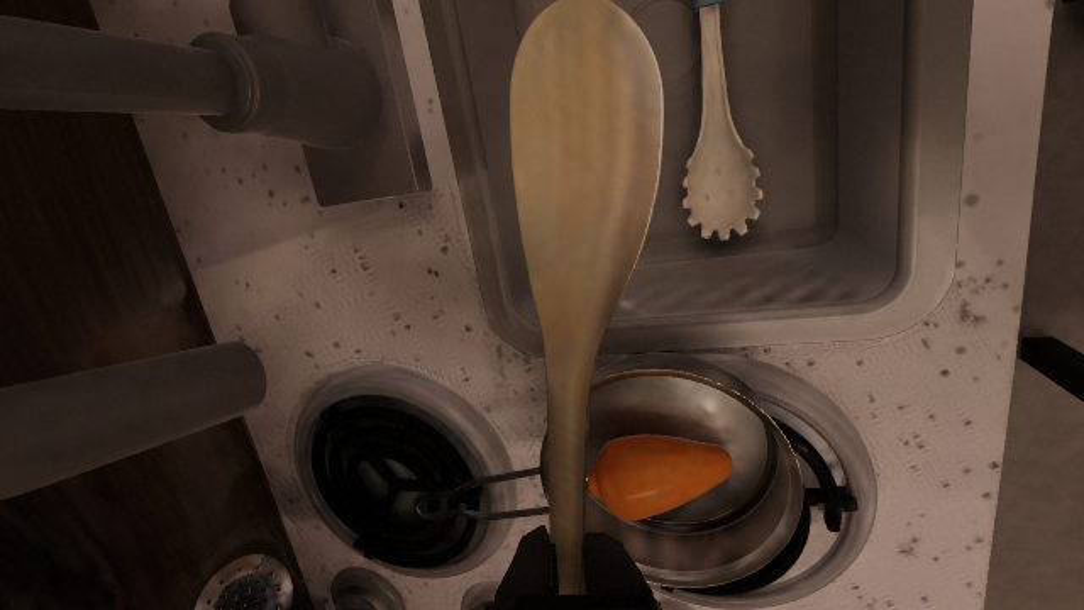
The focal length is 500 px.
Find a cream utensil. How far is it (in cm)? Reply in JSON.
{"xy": [727, 199], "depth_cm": 25.6}
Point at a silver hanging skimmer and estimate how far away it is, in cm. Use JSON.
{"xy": [256, 560], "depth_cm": 29.2}
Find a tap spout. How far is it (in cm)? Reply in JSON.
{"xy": [46, 421], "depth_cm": 8.5}
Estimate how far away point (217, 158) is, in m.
0.25
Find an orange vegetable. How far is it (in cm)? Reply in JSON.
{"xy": [639, 465], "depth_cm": 19.2}
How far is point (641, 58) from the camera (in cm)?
9.6
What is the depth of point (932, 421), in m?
0.20
